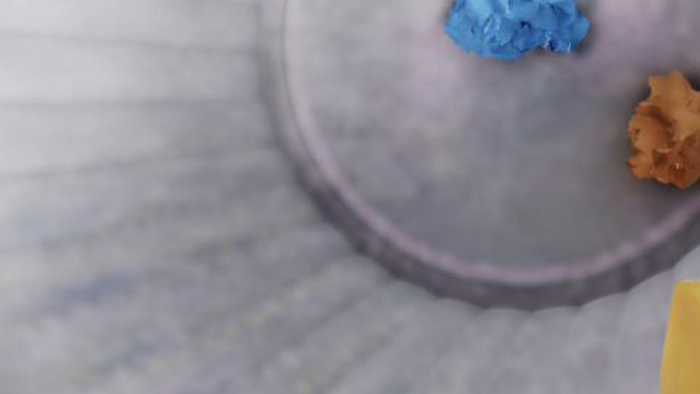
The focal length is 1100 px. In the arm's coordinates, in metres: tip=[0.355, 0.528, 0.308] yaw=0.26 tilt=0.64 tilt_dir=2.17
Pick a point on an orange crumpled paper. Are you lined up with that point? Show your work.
Orange crumpled paper: pixel (670, 134)
Going straight down, the gripper lands at: (622, 159)
Offset right in the image ~ 0.017 m
Offset up in the image ~ 0.010 m
Image right, in the arm's axes = (cos(yaw), sin(yaw)) = (cos(0.26), sin(0.26)) = (0.966, 0.257)
Image up, in the arm's axes = (-sin(yaw), cos(yaw)) = (-0.257, 0.966)
Move = offset right * image right + offset up * image up = 0.017 * (0.966, 0.257) + 0.010 * (-0.257, 0.966) = (0.014, 0.014) m
Goal = tip + move = (0.355, 0.528) + (0.014, 0.014) = (0.369, 0.542) m
Distance to move = sqrt(0.014**2 + 0.014**2) = 0.01980 m
Lined up (within 0.02 m)? 0.01980 < 0.02, so yes
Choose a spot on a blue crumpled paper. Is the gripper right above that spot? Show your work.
Blue crumpled paper: pixel (487, 9)
Going straight down, the gripper lands at: (622, 159)
Offset right in the image ~ -0.042 m
Offset up in the image ~ 0.052 m
Image right, in the arm's axes = (cos(yaw), sin(yaw)) = (cos(0.26), sin(0.26)) = (0.966, 0.257)
Image up, in the arm's axes = (-sin(yaw), cos(yaw)) = (-0.257, 0.966)
Move = offset right * image right + offset up * image up = -0.042 * (0.966, 0.257) + 0.052 * (-0.257, 0.966) = (-0.054, 0.039) m
Goal = tip + move = (0.355, 0.528) + (-0.054, 0.039) = (0.301, 0.567) m
Distance to move = sqrt((-0.054)**2 + 0.039**2) = 0.067 m
Lined up (within 0.02 m)? 0.067 >= 0.02, so no
